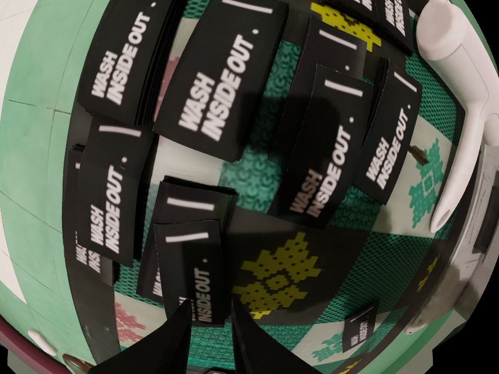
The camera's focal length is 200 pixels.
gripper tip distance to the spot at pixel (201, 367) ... 137 mm.
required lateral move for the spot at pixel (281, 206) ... Right.
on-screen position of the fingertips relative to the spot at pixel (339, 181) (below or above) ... Below.
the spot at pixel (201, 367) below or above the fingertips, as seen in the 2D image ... Below.
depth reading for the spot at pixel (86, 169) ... 95 mm.
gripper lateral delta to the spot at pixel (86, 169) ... Left: 69 mm.
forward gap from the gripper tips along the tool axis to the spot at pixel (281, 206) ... 13 mm.
